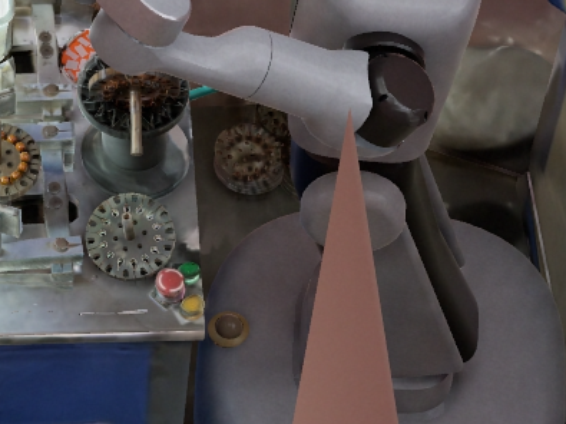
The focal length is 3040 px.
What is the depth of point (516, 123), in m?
5.026
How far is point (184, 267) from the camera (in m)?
4.035
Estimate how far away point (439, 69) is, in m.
3.836
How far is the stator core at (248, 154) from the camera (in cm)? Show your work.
Actual size ≈ 12.6 cm
Edge pixels: (248, 123), (248, 194)
Size in pixels = 194 − 123 = 71 px
Depth = focal length × actual size ÷ size in pixels = 3040 × 12.6 ÷ 71 = 539.5 cm
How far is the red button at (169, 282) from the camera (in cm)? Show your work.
Actual size ≈ 4.9 cm
Edge pixels: (169, 268), (169, 305)
Size in pixels = 305 − 268 = 37 px
Depth = focal length × actual size ÷ size in pixels = 3040 × 4.9 ÷ 37 = 402.6 cm
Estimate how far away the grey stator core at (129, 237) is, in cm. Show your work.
Actual size ≈ 11.8 cm
Edge pixels: (86, 237), (174, 237)
Size in pixels = 174 − 86 = 88 px
Depth = focal length × actual size ÷ size in pixels = 3040 × 11.8 ÷ 88 = 407.6 cm
